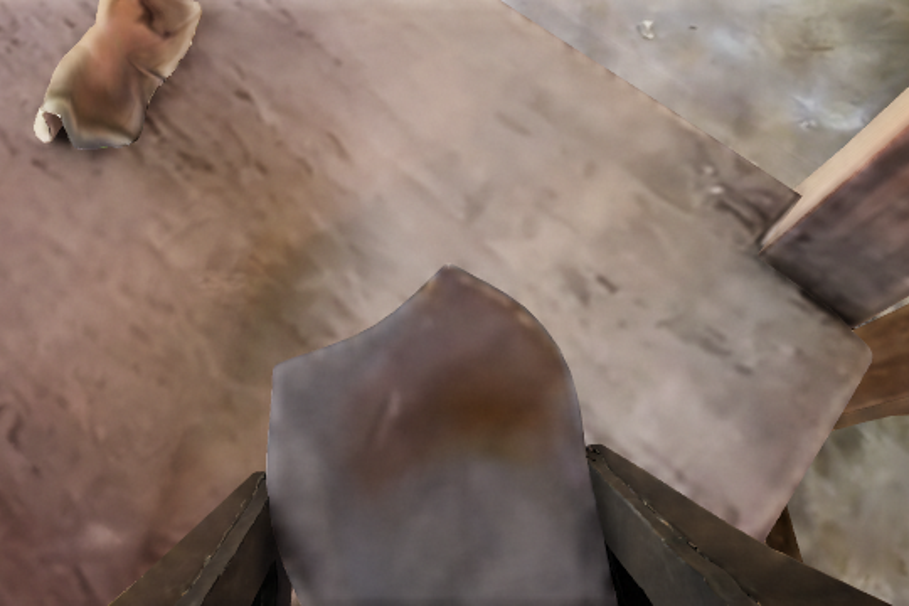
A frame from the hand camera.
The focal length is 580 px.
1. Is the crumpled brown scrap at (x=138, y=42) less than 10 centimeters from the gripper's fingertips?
No
